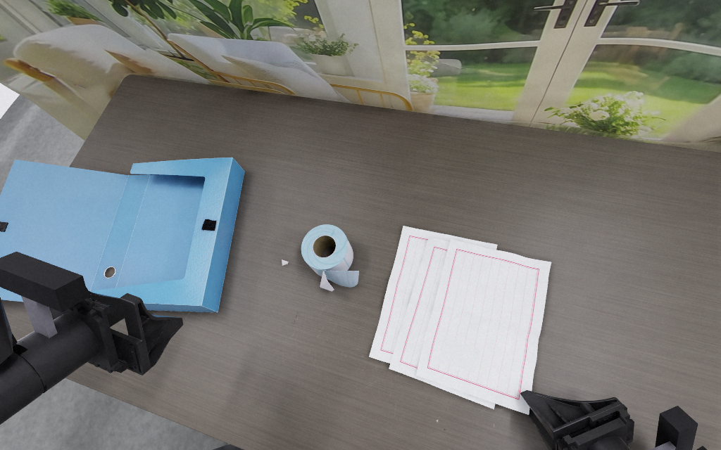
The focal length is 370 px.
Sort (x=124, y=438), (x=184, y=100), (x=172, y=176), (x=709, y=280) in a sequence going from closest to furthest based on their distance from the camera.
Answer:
(x=709, y=280)
(x=172, y=176)
(x=184, y=100)
(x=124, y=438)

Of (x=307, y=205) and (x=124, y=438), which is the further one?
(x=124, y=438)

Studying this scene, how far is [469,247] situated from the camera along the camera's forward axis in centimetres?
68.0

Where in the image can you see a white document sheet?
(472,333)

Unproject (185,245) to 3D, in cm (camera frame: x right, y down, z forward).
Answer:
(-37.0, 4.2, 78.3)

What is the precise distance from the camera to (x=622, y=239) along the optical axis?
25.83 inches

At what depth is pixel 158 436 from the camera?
4.421ft

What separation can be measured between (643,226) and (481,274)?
301 millimetres

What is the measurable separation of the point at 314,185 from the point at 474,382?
485 mm

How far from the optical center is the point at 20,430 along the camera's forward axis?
4.697ft

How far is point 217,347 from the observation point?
2.260 feet

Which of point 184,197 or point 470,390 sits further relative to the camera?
point 184,197

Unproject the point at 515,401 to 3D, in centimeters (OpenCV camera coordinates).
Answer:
(23.8, 27.3, 57.1)

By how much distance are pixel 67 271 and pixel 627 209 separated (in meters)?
0.832

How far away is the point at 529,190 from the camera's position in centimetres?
71.8

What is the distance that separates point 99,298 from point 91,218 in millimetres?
466

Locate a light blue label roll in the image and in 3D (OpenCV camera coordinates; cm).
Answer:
(315,241), at (-8.3, 3.0, 67.7)

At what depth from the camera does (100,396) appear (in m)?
1.436

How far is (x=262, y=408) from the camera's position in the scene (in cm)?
63.6
